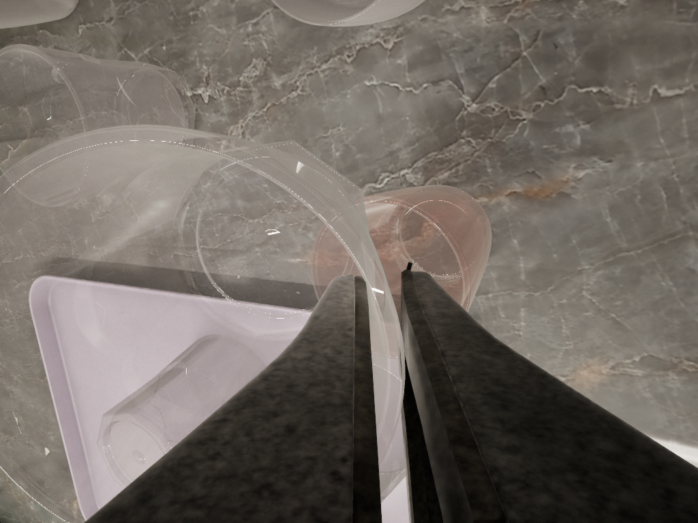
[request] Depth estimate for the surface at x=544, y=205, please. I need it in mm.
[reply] 282mm.
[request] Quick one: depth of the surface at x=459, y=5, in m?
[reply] 0.273m.
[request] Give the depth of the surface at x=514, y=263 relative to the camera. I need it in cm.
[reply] 29.8cm.
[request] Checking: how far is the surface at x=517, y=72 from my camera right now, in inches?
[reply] 10.6in.
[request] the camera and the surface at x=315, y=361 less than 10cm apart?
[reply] Yes.
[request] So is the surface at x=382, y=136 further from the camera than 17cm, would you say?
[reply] Yes.
